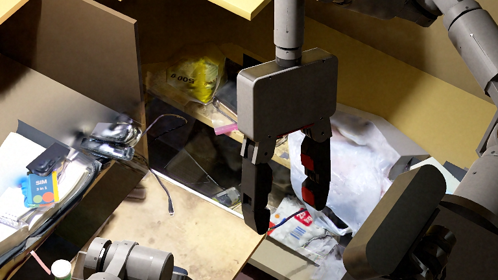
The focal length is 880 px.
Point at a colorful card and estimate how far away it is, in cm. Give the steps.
Location: (47, 194)
Edge pixels: (27, 190), (57, 186)
Size in pixels = sqrt((57 - 27)^2 + (190 - 186)^2) = 30 px
Physical size ≈ 5.4 cm
Distance = focal length * physical size / size in pixels = 880 * 5.4 / 30 = 158.4 cm
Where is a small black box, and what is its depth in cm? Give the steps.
Location: (43, 164)
Edge pixels: (34, 173), (66, 147)
Size in pixels = sqrt((66 - 34)^2 + (173 - 147)^2) = 41 px
Physical size ≈ 7.9 cm
Distance = focal length * physical size / size in pixels = 880 * 7.9 / 41 = 169.6 cm
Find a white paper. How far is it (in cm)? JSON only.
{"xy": [13, 207], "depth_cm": 156.9}
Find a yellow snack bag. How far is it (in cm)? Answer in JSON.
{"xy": [192, 64], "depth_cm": 205.9}
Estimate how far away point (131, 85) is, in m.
1.720
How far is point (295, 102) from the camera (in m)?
1.442
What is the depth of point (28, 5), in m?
1.726
